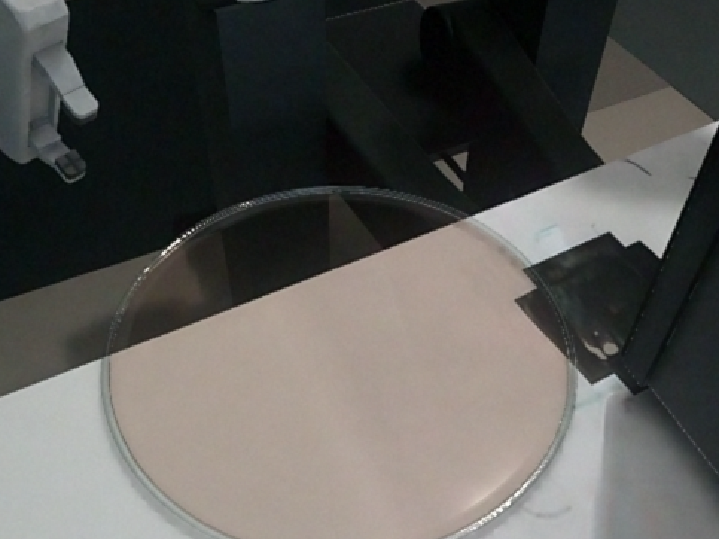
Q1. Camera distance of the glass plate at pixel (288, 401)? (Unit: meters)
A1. Depth: 0.60 m.

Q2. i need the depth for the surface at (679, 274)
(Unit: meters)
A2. Close to 0.51 m.

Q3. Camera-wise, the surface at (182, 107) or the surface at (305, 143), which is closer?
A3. The surface at (305, 143) is closer to the camera.

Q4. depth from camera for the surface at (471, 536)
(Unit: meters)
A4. It's about 0.53 m away.

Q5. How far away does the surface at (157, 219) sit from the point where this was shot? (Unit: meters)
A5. Around 1.83 m.

